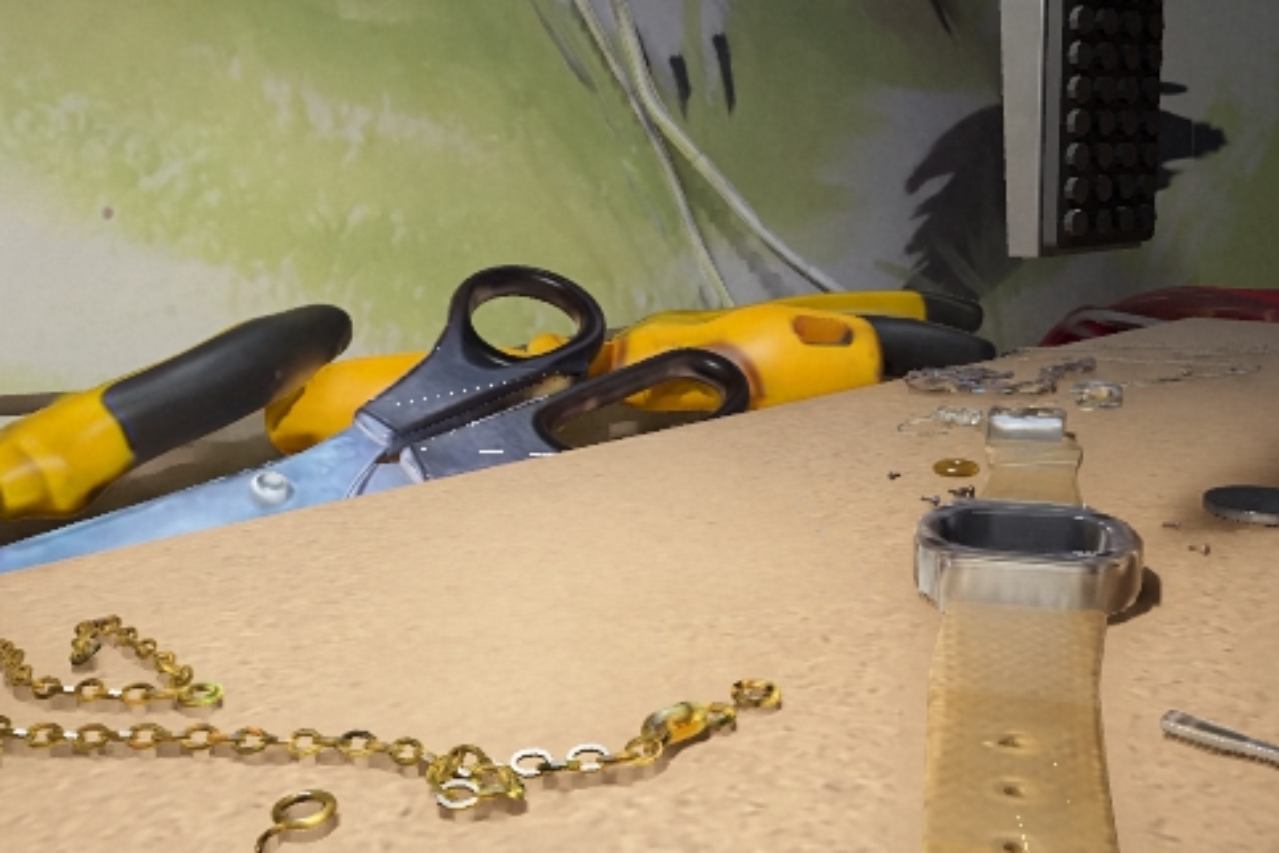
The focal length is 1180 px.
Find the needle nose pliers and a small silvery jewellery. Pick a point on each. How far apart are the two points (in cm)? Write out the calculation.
Needle nose pliers: pixel (186, 409), depth ≈ 25.5 cm
Small silvery jewellery: pixel (1094, 393), depth ≈ 27.1 cm
Gap in the image plane ≈ 20.3 cm
Depth gap = 27.1 - 25.5 = 1.6 cm
Total distance = √(gap in the image plane² + depth gap²) = √(20.3² + 1.6²) = 20.4 cm
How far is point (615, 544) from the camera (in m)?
0.18
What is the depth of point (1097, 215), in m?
0.14
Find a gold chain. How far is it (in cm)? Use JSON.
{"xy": [684, 713], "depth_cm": 11.4}
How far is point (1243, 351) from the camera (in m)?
0.34
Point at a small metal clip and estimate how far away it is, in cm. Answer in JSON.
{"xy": [1203, 735], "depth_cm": 11.0}
